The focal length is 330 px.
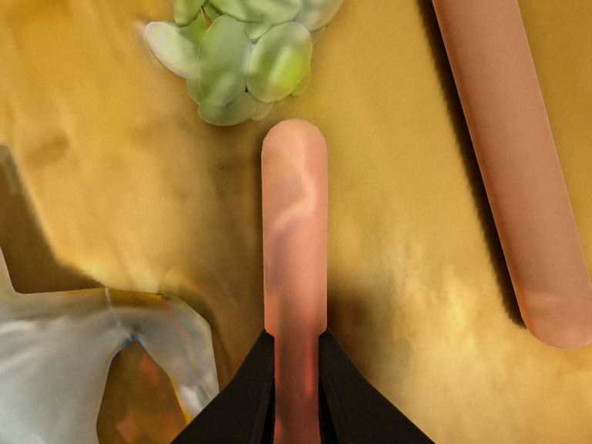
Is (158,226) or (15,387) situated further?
(158,226)

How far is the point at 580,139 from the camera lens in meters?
0.101

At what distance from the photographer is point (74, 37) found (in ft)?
0.380

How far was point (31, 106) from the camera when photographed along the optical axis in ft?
0.397

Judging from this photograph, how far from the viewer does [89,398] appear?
0.109m

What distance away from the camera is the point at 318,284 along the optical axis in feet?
0.301

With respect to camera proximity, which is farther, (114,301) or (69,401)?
(114,301)

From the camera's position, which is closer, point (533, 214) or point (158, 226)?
point (533, 214)

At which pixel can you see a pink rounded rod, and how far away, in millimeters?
[299, 256], 88 millimeters

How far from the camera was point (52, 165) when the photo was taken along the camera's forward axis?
4.85 inches

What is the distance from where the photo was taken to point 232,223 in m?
0.118

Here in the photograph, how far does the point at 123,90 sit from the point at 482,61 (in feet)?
0.372

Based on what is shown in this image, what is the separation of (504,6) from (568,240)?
6.3 cm

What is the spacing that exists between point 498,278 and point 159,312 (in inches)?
4.73

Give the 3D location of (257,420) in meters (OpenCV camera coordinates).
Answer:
(-0.007, 0.036, 0.060)

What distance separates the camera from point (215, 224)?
0.119 meters

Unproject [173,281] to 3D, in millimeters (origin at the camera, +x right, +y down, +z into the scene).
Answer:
(-46, 22, 124)

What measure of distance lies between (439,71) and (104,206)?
0.410ft
